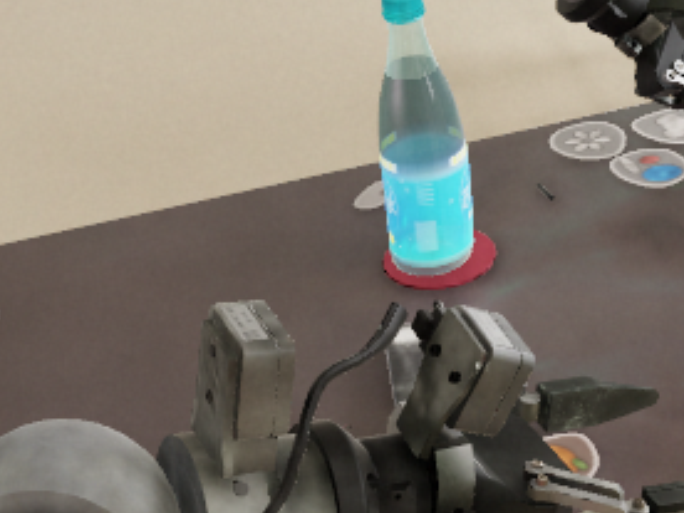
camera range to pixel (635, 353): 142.5 centimetres
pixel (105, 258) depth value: 164.7 centimetres
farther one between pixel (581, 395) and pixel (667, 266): pixel (667, 266)
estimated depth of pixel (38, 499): 74.5 centimetres
